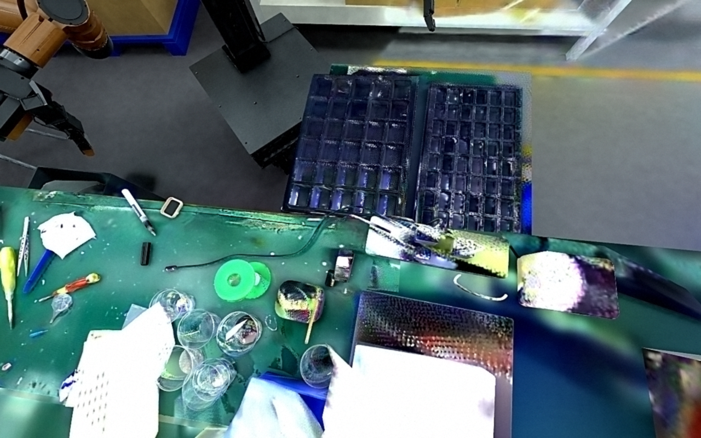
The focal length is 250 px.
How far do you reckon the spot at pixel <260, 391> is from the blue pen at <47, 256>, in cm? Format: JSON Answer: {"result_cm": 59.2}
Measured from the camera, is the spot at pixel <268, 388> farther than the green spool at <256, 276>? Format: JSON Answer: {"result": false}
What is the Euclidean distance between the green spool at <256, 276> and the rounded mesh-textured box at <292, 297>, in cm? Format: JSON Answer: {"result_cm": 9.1}
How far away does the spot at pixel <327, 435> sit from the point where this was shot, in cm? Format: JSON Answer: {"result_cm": 34.2}
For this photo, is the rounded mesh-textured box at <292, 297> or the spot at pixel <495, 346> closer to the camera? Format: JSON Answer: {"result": "spot at pixel <495, 346>"}
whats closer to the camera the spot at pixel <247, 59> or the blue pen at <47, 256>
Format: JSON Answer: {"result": "blue pen at <47, 256>"}
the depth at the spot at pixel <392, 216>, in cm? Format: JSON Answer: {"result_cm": 54.8}
